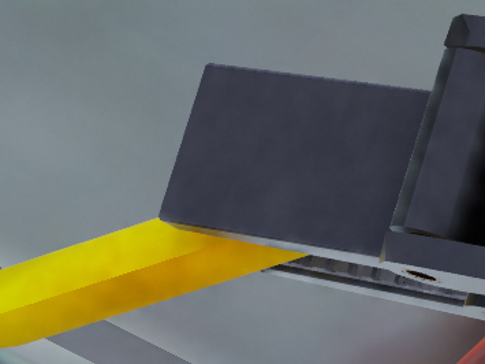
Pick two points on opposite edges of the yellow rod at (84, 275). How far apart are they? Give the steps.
Physical size: about 1.2 cm
Edge pixels: (74, 244), (99, 321)
Size in the image = sqrt((99 - 74)^2 + (321 - 244)^2) = 81 px
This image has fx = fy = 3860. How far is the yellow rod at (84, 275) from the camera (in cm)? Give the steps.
Distance from the camera = focal length * physical size / size in the image = 3860 * 1.2 / 81 = 57.2 cm
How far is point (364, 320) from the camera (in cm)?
133.7
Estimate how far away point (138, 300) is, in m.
0.555
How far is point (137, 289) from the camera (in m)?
0.553
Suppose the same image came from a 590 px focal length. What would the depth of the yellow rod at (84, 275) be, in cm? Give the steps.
Distance from the camera = focal length * physical size / size in the image = 590 * 1.2 / 81 = 8.7 cm
